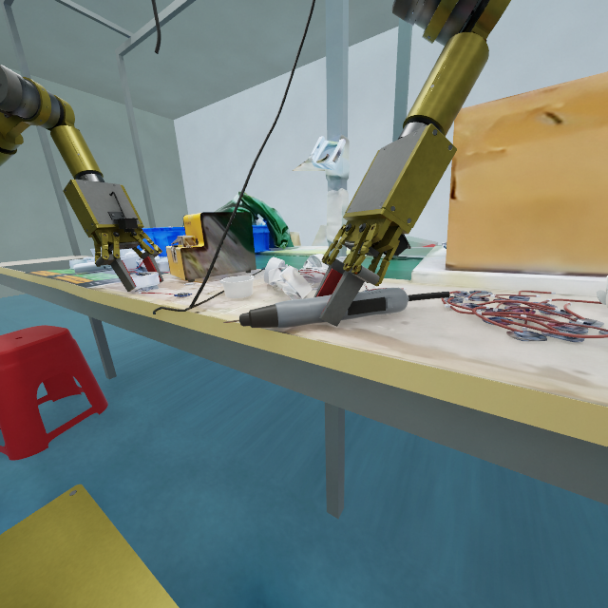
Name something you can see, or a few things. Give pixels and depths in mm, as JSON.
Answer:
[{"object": "white board", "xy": [434, 275], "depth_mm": 483}, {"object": "red stool", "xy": [31, 351], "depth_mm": 1047}, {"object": "small disc", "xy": [498, 319], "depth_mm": 295}, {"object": "grey electric screwdriver", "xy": [285, 317], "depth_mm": 288}]

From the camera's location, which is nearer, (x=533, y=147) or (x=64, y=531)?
(x=533, y=147)

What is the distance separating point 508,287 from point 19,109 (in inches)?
33.55

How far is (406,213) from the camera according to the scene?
26.2 centimetres

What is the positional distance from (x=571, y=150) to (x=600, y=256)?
6.22 inches

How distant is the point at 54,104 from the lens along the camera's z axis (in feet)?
1.532

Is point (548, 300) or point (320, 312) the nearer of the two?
point (320, 312)

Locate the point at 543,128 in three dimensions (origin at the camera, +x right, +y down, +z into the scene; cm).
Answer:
(34.4, -25.2, 37.7)

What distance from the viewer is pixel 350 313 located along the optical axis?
1.001ft

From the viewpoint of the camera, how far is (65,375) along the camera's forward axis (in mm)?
1376

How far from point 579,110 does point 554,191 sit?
101 mm

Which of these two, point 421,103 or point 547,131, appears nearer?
point 421,103

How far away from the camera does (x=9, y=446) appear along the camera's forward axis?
3.339ft

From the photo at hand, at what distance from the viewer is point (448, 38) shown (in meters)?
0.282

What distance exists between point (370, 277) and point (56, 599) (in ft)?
2.289

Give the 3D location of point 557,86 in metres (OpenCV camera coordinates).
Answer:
(0.347, -0.297, 0.360)

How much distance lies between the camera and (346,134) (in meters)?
0.521

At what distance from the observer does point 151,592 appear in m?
0.424
